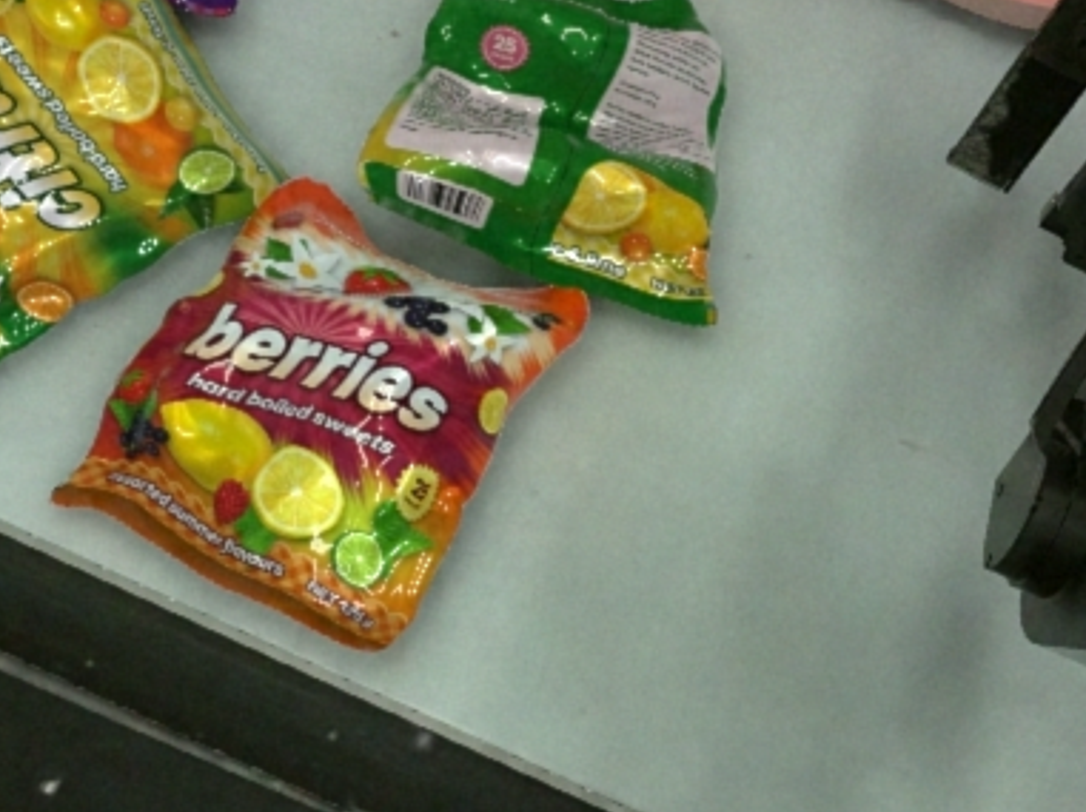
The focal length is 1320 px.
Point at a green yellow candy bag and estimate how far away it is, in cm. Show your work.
Location: (551, 178)
Edges: (410, 74), (718, 168)
Span in pixels = sqrt((718 - 410)^2 + (168 - 74)^2) = 322 px
Actual span ≈ 12.3 cm
Depth = focal length * actual span / span in pixels = 1320 * 12.3 / 322 = 50.4 cm
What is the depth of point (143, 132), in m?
0.475
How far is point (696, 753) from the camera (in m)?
0.434
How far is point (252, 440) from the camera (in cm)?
43.3
